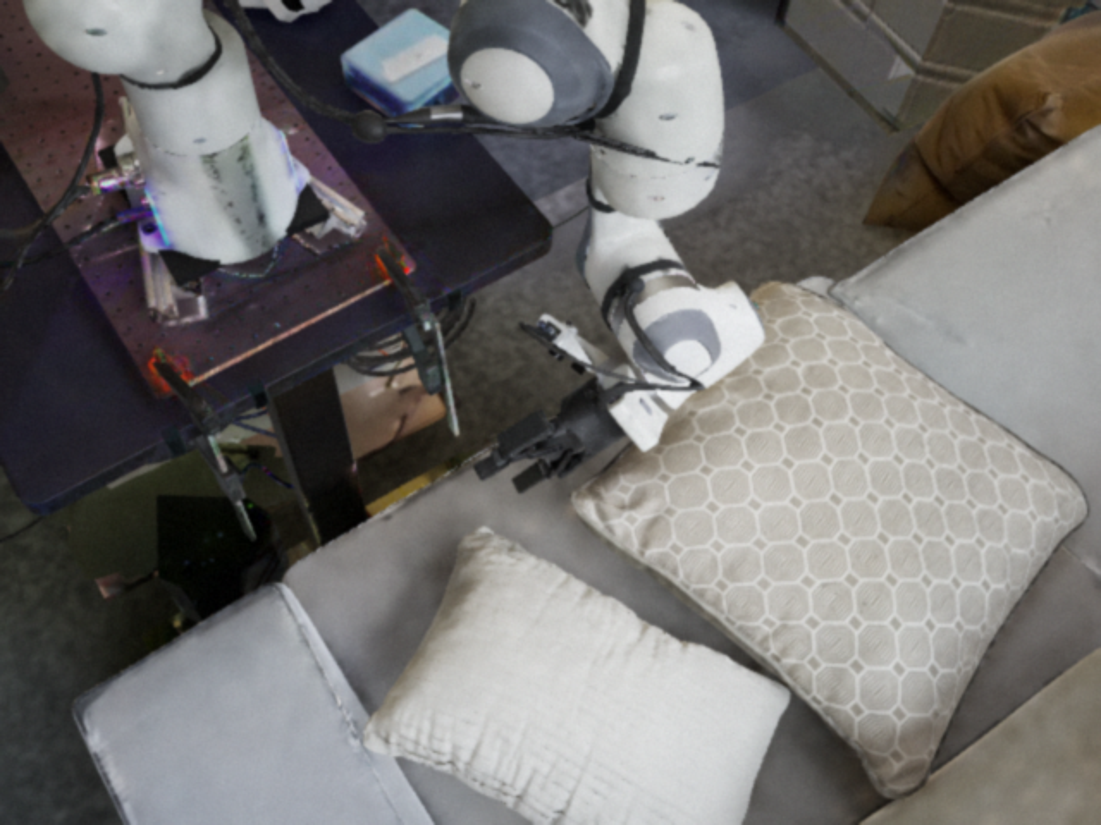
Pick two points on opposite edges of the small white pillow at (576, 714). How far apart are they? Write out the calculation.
Actual span ≈ 38.2 cm
Edges: (424, 636), (748, 803)
Span in the image = √((748 - 424)² + (803 - 636)²) = 365 px
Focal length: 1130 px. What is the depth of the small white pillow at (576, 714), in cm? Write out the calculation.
Distance from the camera = focal length · actual span / span in the image = 1130 · 38.2 / 365 = 118.3 cm
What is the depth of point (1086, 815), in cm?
97.7
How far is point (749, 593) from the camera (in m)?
1.250
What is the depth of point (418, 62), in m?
1.296
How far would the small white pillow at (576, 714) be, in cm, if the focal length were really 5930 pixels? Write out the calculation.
Distance from the camera = focal length · actual span / span in the image = 5930 · 38.2 / 365 = 620.6 cm
